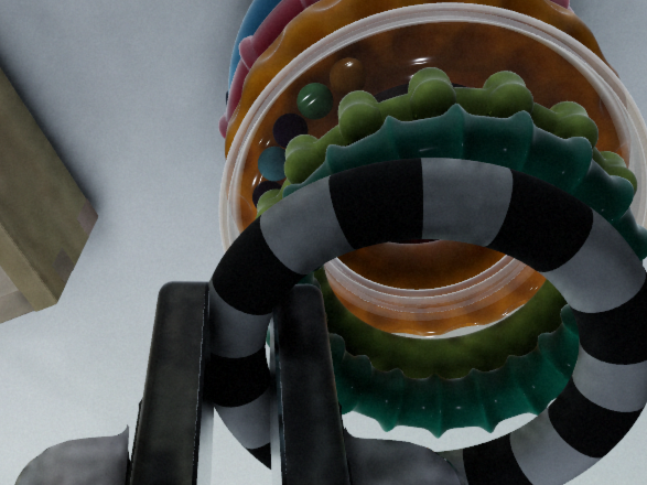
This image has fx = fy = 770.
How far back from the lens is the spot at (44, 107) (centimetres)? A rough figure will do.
24 cm
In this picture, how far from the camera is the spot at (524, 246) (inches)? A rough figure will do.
4 in
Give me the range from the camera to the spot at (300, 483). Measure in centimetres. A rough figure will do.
8 cm
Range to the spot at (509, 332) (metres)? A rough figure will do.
0.15 m
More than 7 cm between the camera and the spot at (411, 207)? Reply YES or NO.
YES
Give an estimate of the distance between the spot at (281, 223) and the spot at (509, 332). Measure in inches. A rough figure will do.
3 in
